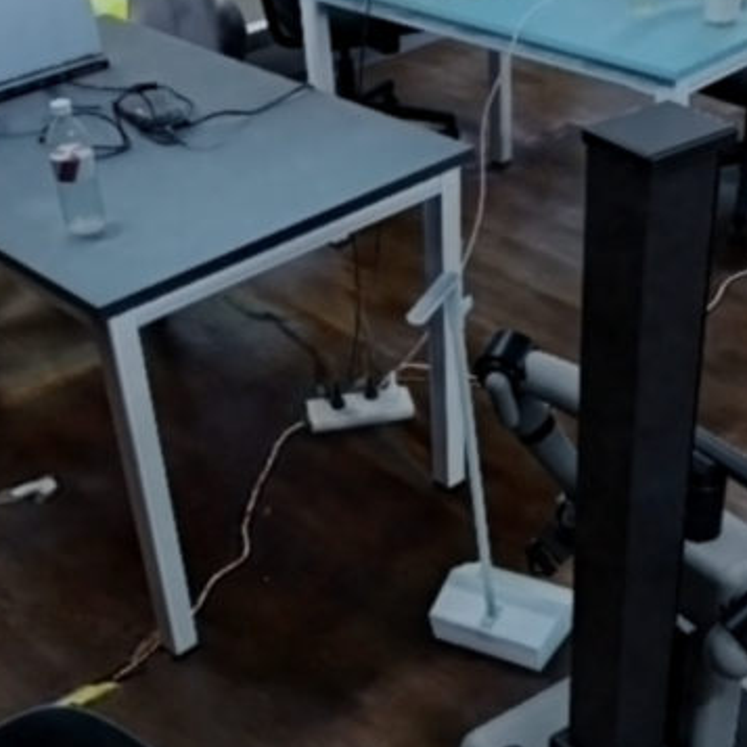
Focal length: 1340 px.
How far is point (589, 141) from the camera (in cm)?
141.6
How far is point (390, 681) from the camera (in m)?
2.50
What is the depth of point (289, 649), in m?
2.57
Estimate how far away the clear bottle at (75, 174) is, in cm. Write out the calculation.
Actual size ≈ 19.5 cm
Endpoints: (62, 115), (88, 234)
Apparent size = √((88 − 62)² + (234 − 115)²) = 122 px
Depth = focal length × actual size ÷ apparent size = 1340 × 19.5 ÷ 122 = 214.2 cm
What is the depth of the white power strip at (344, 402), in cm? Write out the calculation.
Actual size ≈ 25.0 cm
Endpoints: (306, 408), (410, 394)
Apparent size = √((410 − 306)² + (408 − 394)²) = 105 px
Depth = focal length × actual size ÷ apparent size = 1340 × 25.0 ÷ 105 = 319.0 cm
